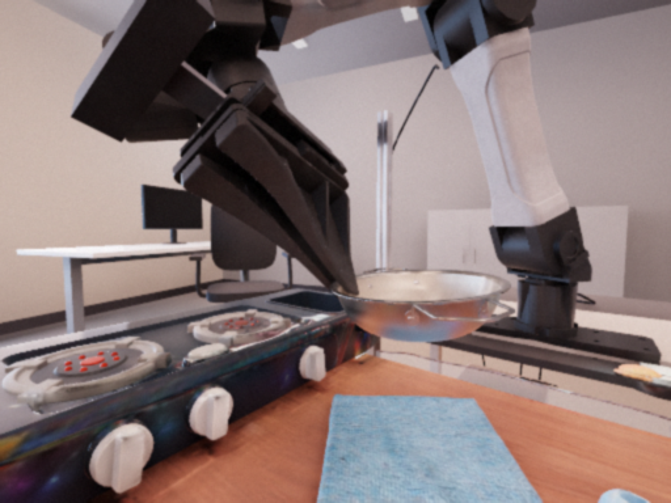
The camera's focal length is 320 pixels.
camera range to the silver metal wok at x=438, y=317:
12.3 cm
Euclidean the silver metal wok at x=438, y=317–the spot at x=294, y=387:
17.4 cm
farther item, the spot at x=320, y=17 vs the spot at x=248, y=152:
The spot at x=320, y=17
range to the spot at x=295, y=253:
20.0 cm
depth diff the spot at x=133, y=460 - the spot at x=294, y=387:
-10.5 cm
